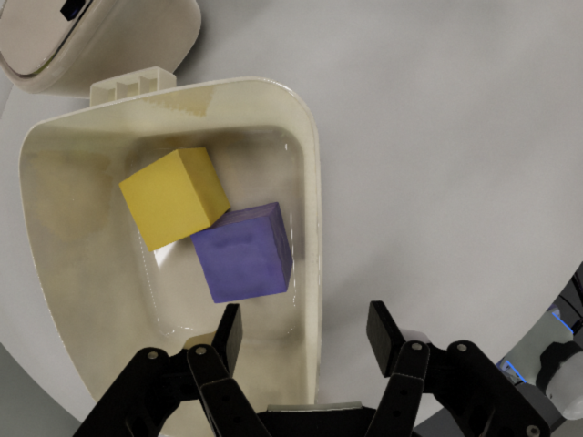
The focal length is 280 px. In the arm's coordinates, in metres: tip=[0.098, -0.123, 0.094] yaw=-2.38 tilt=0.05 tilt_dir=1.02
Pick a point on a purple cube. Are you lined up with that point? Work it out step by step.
Purple cube: at (252, 246)
Going straight down, the gripper lands at: (305, 250)
Gap right in the picture ~ -0.038 m
Gap up in the picture ~ 0.020 m
Picture right, in the arm's axes = (cos(yaw), sin(yaw)) = (cos(-2.38), sin(-2.38)) = (-0.724, -0.690)
Picture up, in the arm's axes = (-sin(yaw), cos(yaw)) = (0.690, -0.724)
Move = gap right * picture right + gap up * picture up = -0.038 * (-0.724, -0.690) + 0.020 * (0.690, -0.724) = (0.041, 0.012) m
Target = tip + move = (0.098, -0.123) + (0.041, 0.012) = (0.139, -0.111) m
Length of the move = sqrt(0.041**2 + 0.012**2) = 0.043 m
Lined up (within 0.02 m)? 0.043 >= 0.02, so no
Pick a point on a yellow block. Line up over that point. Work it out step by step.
Yellow block: at (161, 205)
Going straight down, the gripper lands at: (305, 250)
Gap right in the picture ~ -0.105 m
Gap up in the picture ~ 0.049 m
Picture right, in the arm's axes = (cos(yaw), sin(yaw)) = (cos(-2.38), sin(-2.38)) = (-0.724, -0.690)
Picture up, in the arm's axes = (-sin(yaw), cos(yaw)) = (0.690, -0.724)
Move = gap right * picture right + gap up * picture up = -0.105 * (-0.724, -0.690) + 0.049 * (0.690, -0.724) = (0.110, 0.037) m
Target = tip + move = (0.098, -0.123) + (0.110, 0.037) = (0.208, -0.086) m
Length of the move = sqrt(0.110**2 + 0.037**2) = 0.116 m
Lined up to begin with (within 0.02 m)? 0.116 >= 0.02, so no
